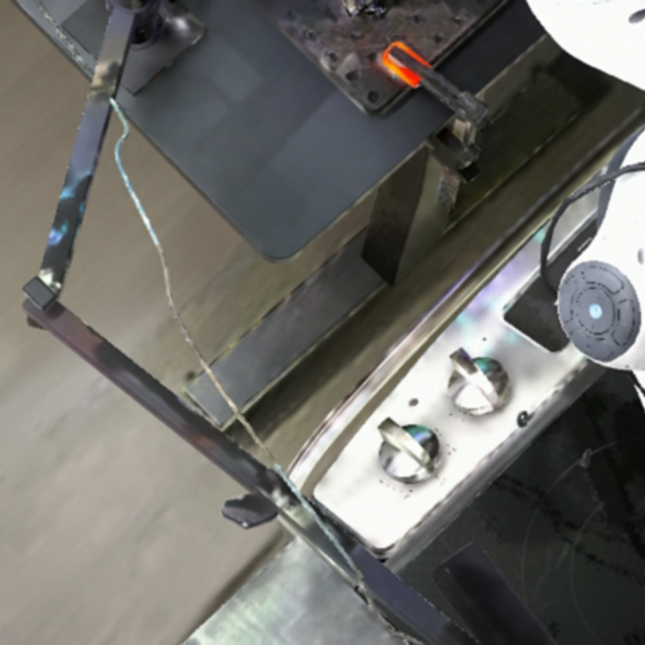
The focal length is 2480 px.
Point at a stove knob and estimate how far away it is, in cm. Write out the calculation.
Location: (485, 383)
Opposite edges: (451, 375), (506, 396)
Size in pixels = sqrt((506 - 451)^2 + (396 - 375)^2) = 59 px
Physical size ≈ 5.0 cm
Distance = focal length * physical size / size in pixels = 2480 * 5.0 / 59 = 210.2 cm
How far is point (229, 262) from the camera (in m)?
3.027
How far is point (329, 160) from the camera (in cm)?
208.1
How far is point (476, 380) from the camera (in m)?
2.011
